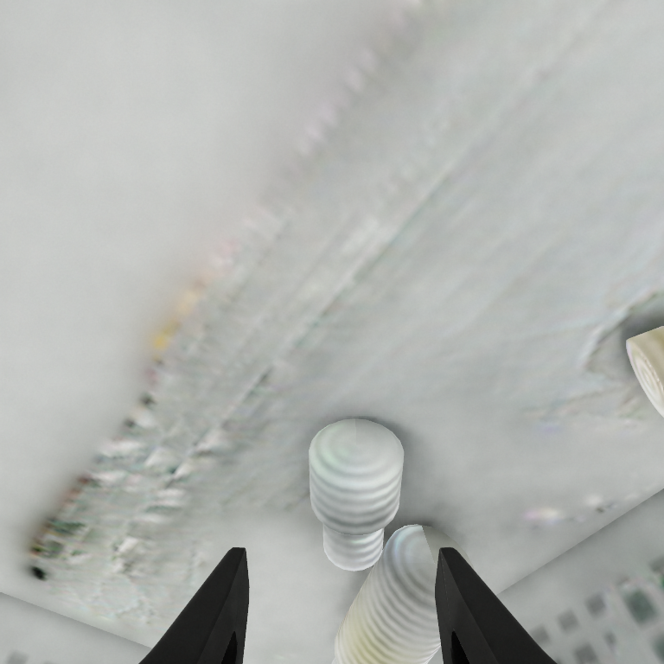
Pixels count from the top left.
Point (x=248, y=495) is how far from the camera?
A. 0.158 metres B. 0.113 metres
A.
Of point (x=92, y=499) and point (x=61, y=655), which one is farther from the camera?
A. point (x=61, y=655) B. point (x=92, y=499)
A.
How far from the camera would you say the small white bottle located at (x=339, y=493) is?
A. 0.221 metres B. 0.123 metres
B.
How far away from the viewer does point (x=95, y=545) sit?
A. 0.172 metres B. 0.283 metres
A.
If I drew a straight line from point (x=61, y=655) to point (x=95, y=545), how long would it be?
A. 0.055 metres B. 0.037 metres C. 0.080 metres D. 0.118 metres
A.
